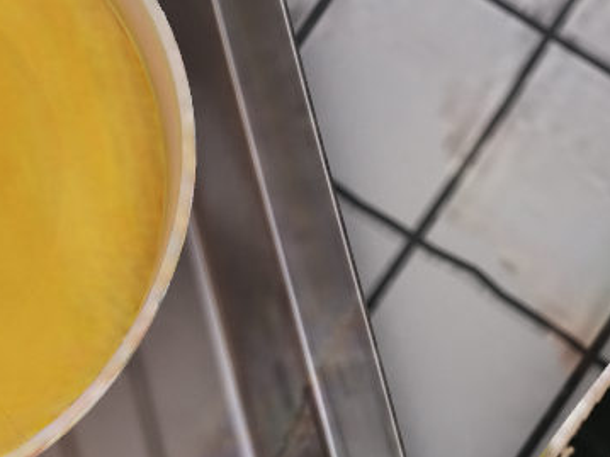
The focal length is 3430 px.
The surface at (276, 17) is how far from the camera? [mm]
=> 604
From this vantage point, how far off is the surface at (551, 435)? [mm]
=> 604
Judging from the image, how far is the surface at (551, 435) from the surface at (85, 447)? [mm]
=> 82
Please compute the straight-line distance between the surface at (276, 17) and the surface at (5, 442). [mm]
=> 102
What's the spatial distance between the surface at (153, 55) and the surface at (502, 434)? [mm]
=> 95
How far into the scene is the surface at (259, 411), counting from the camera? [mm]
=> 598
